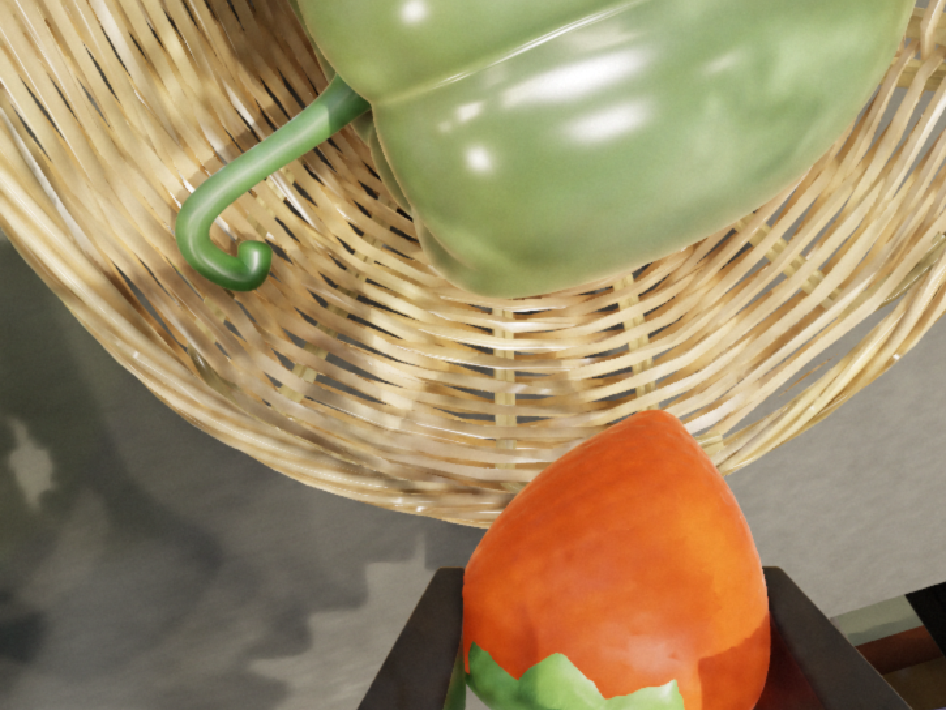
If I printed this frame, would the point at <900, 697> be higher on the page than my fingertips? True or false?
false
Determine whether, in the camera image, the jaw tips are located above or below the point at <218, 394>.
below
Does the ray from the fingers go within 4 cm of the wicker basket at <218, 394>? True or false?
false
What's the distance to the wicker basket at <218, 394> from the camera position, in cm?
13.8
